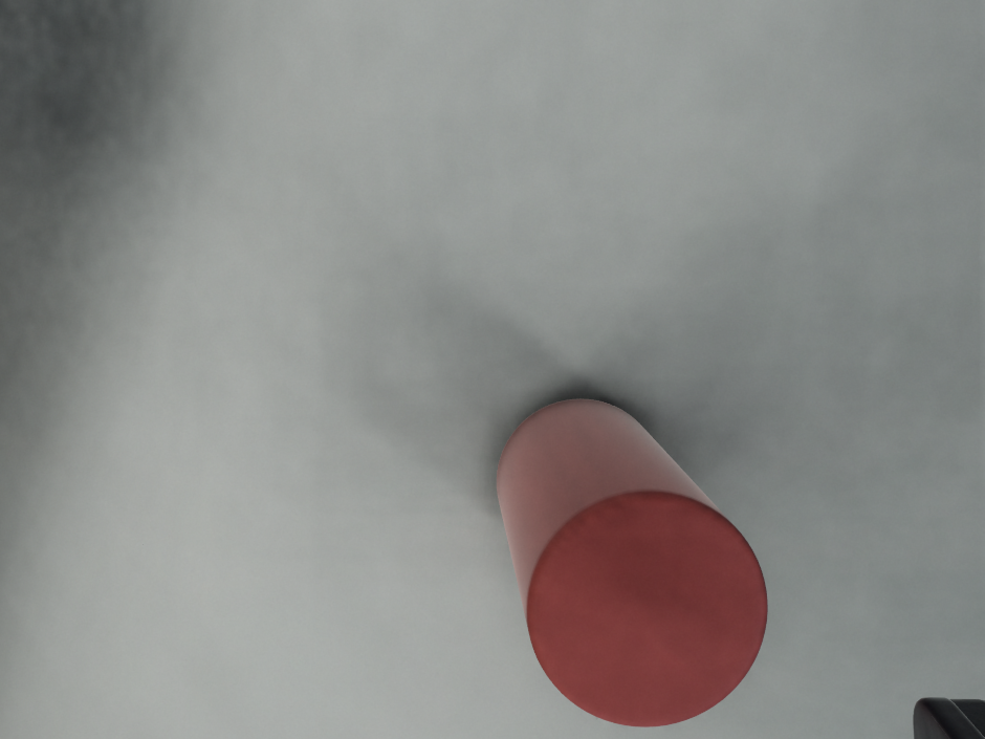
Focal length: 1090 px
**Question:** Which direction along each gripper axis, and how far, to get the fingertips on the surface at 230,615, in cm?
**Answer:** Move the gripper 3.6 cm to the left, 1.9 cm down and 7.7 cm forward.

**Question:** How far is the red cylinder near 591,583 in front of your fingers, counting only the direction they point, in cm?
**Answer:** That'd be 1.7 cm.

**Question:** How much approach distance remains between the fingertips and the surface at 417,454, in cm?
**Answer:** 7.8 cm from the fingertips.

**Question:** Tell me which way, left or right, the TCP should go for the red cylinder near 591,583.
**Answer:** My answer: right.

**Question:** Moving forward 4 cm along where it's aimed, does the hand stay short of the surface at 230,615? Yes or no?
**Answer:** Yes

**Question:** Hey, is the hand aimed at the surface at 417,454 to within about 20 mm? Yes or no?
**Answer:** Yes

